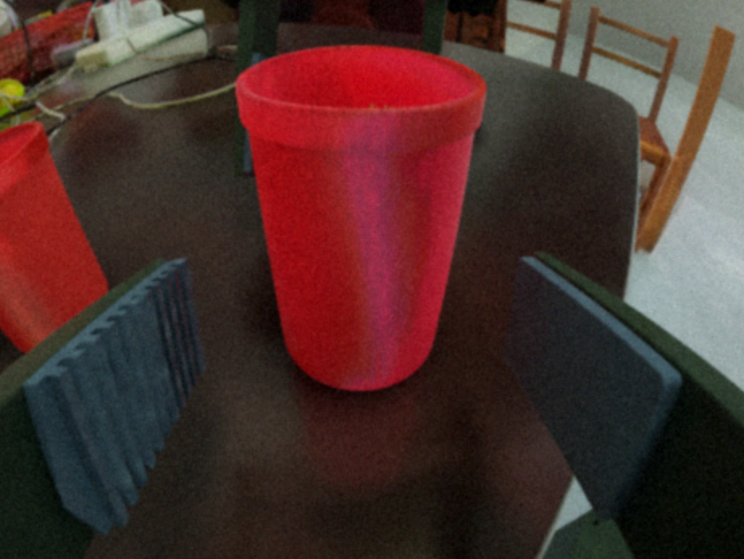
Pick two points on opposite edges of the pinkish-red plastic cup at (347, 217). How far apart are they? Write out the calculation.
Actual span ≈ 4.1 cm
Opposite edges: (266, 234), (464, 194)
Span in pixels = √((464 - 266)² + (234 - 194)²) = 202 px
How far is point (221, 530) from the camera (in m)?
0.093
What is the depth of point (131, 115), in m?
0.277
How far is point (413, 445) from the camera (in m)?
0.105
